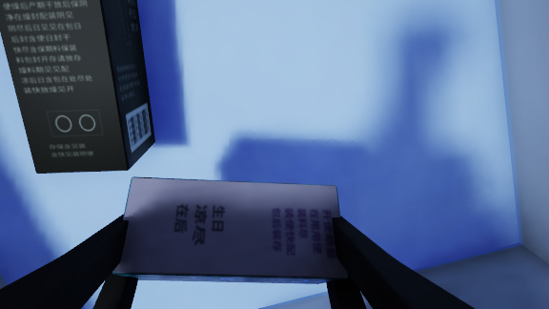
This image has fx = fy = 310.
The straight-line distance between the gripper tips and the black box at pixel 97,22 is 3.4 inches.
